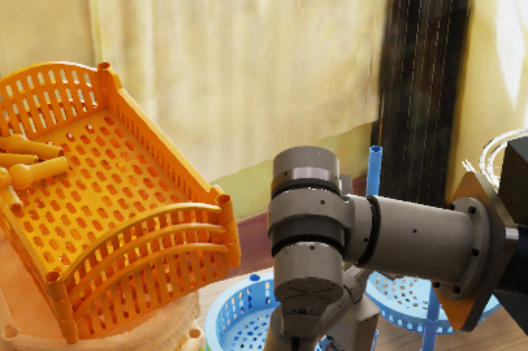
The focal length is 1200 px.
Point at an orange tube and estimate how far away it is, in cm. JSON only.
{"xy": [20, 173], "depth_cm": 188.1}
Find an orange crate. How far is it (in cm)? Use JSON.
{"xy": [202, 277], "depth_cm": 183.1}
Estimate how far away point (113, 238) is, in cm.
165.9
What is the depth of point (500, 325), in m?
2.219
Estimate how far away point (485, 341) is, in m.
2.188
